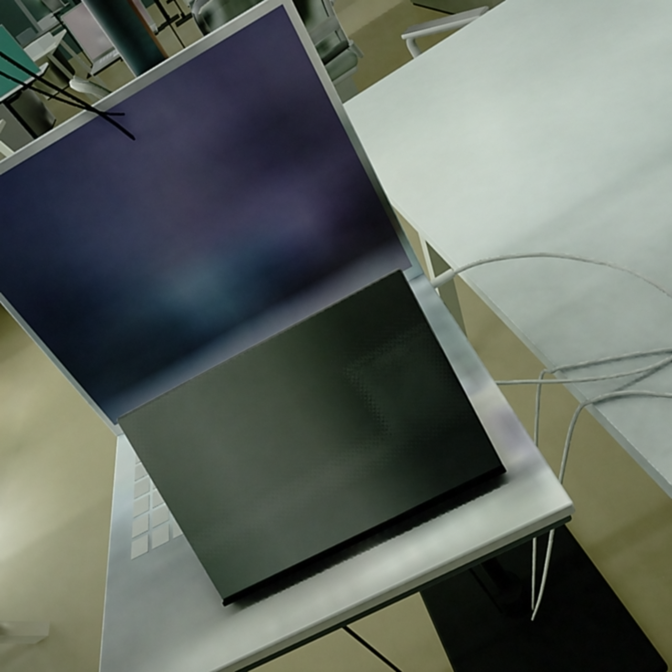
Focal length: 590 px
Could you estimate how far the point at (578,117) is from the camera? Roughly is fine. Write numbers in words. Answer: Seventy-six centimetres.
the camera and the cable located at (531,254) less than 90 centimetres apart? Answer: Yep.
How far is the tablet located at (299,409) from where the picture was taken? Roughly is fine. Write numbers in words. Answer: Thirty-five centimetres.
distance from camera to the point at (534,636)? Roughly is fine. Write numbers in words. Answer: One hundred four centimetres.
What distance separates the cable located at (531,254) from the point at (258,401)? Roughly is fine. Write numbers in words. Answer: Twenty-seven centimetres.
